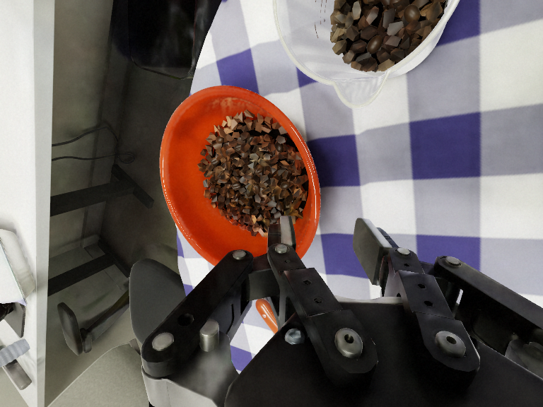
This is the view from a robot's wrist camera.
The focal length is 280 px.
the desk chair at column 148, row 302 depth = 99.8 cm
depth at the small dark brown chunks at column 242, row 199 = 27.1 cm
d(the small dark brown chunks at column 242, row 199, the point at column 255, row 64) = 12.3 cm
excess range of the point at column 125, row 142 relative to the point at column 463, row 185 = 136.2 cm
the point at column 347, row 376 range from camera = 6.4 cm
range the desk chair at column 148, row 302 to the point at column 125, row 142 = 97.1 cm
